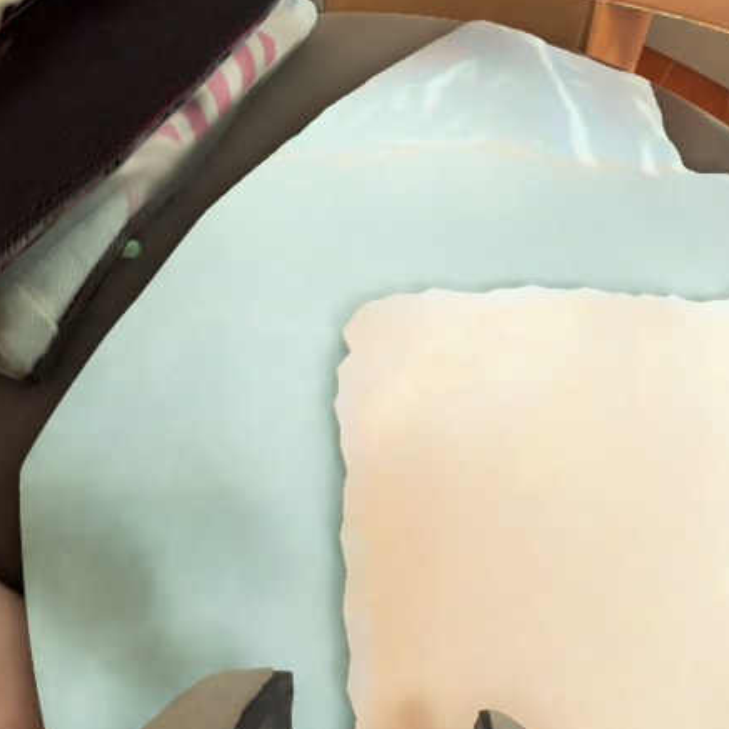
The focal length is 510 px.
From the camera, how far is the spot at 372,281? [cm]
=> 15.5
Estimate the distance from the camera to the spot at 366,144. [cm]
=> 18.8
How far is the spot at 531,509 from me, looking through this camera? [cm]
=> 11.9
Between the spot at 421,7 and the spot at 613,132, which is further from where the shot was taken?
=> spot at 421,7
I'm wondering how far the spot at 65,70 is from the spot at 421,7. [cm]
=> 32.7
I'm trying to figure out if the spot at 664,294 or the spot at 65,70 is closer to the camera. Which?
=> spot at 65,70
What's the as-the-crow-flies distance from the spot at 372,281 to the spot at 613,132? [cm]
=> 14.5
